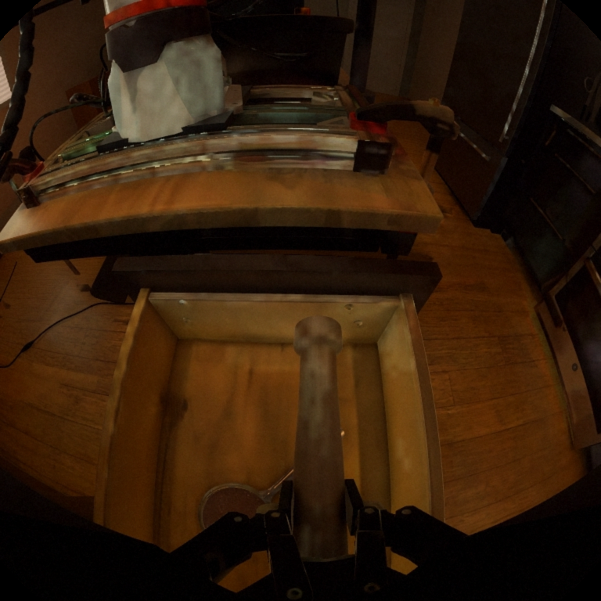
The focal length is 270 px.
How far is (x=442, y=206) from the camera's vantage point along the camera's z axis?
4.957 feet

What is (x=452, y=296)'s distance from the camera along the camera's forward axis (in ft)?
3.651

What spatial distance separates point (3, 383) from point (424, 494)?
5.603 feet

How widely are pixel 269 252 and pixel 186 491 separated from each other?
1083mm

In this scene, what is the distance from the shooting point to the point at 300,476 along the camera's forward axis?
142mm

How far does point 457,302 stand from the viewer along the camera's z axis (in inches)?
43.08

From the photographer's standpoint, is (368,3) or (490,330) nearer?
(368,3)

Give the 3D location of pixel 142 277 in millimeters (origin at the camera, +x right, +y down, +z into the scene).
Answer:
(-149, -22, 229)

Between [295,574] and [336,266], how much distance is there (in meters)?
0.211

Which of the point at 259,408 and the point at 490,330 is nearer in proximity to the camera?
the point at 259,408

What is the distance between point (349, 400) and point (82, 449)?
104.2cm

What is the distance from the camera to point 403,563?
0.491 feet

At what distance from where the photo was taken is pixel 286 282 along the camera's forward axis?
0.776 feet

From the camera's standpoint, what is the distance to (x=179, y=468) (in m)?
0.224

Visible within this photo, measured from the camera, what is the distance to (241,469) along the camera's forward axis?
0.230 m

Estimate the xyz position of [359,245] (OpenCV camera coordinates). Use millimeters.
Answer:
(64, -60, 289)
